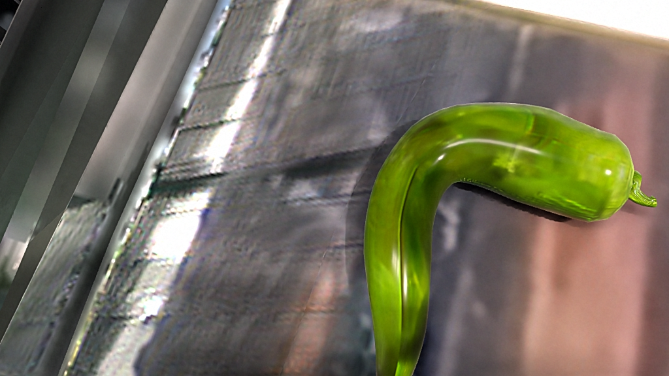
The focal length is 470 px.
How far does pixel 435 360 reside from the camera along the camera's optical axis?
0.199 meters

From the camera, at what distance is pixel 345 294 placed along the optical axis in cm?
21.1

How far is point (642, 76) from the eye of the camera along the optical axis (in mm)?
237

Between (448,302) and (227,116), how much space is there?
0.141 meters

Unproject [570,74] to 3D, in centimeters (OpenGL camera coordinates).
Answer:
(12.1, 5.8, -24.1)

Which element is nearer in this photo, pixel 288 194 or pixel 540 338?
pixel 540 338

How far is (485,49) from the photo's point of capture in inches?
9.80

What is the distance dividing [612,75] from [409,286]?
0.158 metres

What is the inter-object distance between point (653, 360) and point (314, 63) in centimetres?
20.6

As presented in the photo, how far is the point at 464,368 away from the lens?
7.77 inches

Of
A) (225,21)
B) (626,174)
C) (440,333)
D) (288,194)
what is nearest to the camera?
(626,174)

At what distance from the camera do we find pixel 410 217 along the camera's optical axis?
0.619 feet

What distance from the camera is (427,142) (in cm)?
19.8

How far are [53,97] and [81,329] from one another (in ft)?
0.354

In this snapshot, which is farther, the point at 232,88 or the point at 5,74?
the point at 232,88

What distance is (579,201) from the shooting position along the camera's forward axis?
0.187m

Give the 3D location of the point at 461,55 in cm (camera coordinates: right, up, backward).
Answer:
(6.7, 7.1, -24.9)
